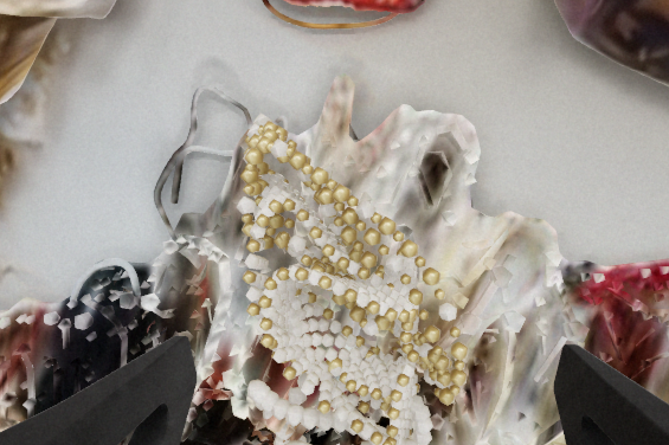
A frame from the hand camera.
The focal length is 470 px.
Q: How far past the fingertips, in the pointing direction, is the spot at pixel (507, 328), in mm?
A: 50mm
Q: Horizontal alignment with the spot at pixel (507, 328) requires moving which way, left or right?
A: right
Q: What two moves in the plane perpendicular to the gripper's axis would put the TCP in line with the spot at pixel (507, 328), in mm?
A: right by 47mm, down by 32mm
